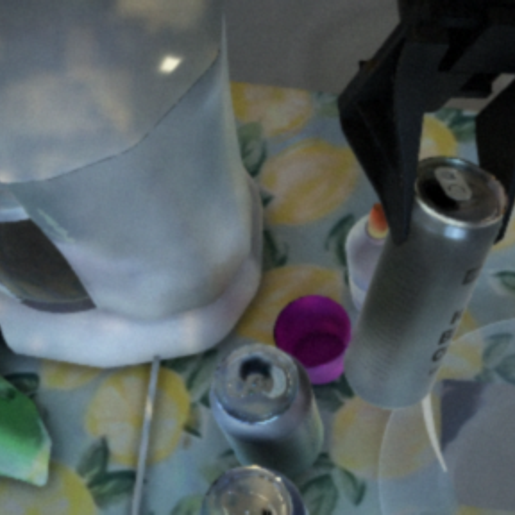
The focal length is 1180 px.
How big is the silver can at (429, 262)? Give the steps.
Physical size ≈ 15.7 cm
Edges: (369, 404), (472, 163)
Apparent size = √((472 − 369)² + (404 − 163)²) = 262 px
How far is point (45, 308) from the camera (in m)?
0.838
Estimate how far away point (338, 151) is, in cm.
94.3
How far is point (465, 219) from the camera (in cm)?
61.3
